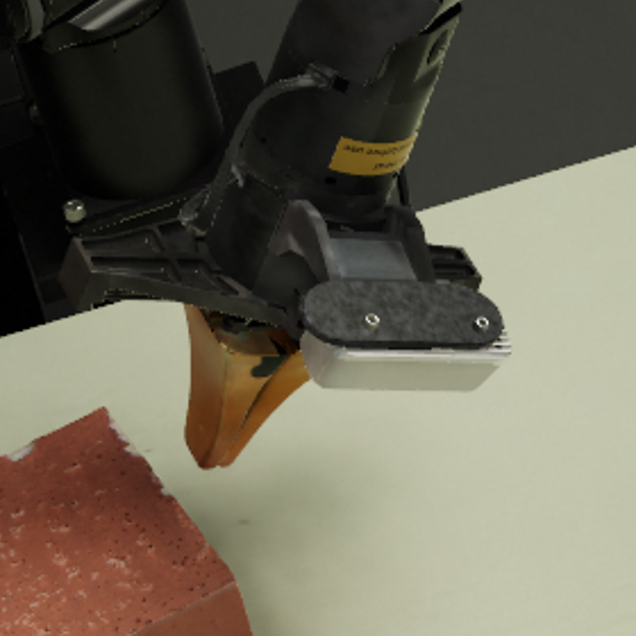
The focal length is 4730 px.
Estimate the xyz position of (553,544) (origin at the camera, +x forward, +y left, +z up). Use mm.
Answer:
(1800, -90, -86)

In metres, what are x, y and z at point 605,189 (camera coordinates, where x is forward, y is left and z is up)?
(1.946, -0.118, 0.053)

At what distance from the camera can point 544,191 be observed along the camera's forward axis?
1.953 meters

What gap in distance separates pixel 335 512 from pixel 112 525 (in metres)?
0.101

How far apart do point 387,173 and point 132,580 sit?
18.6cm

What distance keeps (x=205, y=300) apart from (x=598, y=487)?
0.198 metres

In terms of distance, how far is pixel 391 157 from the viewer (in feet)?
5.542

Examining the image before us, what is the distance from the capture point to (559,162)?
3.131 meters

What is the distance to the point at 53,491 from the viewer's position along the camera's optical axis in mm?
1800

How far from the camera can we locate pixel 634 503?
1.808 meters

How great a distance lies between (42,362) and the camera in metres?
1.934

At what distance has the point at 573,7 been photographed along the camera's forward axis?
10.659 feet

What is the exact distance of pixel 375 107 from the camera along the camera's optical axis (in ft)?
5.478

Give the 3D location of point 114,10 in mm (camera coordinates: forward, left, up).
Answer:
(1891, 81, 123)

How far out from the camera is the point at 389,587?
1.800 metres
